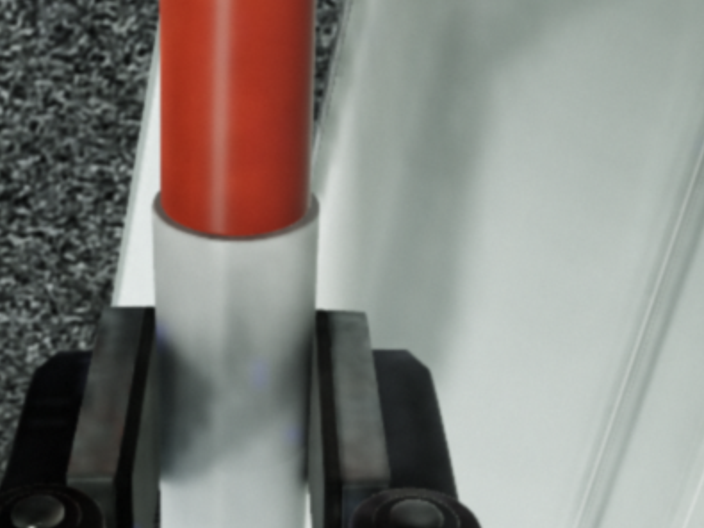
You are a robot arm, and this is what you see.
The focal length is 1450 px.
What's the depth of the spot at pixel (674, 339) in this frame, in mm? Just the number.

261

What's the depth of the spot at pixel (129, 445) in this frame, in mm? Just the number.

143

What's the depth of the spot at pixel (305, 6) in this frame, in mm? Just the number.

146

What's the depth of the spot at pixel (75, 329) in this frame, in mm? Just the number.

989

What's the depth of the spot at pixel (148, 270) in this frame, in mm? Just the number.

739

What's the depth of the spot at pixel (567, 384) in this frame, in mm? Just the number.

269

